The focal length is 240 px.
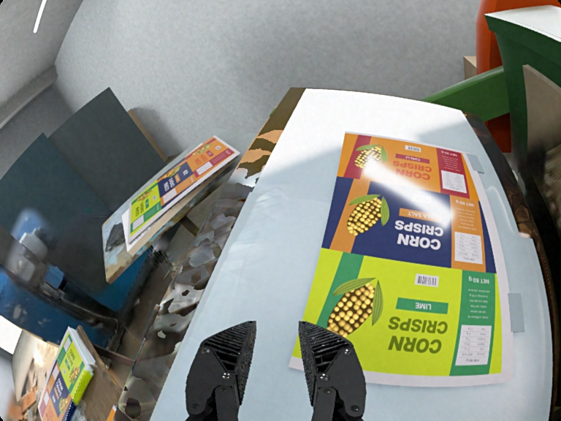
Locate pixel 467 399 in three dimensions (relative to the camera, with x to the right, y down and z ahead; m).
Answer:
(0.225, 0.228, 0.160)

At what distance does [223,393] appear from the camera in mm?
83

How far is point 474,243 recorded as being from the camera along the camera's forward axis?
0.29 metres

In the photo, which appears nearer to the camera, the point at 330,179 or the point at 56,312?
the point at 330,179

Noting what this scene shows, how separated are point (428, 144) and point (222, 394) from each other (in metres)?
0.57

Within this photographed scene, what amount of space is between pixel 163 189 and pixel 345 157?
0.67 meters

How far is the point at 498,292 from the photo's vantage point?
0.766ft

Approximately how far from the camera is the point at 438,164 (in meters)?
0.41

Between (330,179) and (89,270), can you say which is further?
(89,270)

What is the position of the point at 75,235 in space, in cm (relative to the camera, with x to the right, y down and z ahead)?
(-148.2, 18.2, 128.4)

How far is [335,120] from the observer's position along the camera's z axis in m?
0.56

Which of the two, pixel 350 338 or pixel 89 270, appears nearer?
pixel 350 338

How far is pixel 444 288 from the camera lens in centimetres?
26.1

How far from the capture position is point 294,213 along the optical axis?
1.252ft

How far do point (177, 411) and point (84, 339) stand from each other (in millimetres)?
796

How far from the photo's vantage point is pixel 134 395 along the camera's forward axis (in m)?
0.21

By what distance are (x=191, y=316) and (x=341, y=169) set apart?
13.78 inches

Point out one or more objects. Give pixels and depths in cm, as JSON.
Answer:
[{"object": "printed sheet", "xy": [407, 267], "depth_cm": 29.2}]
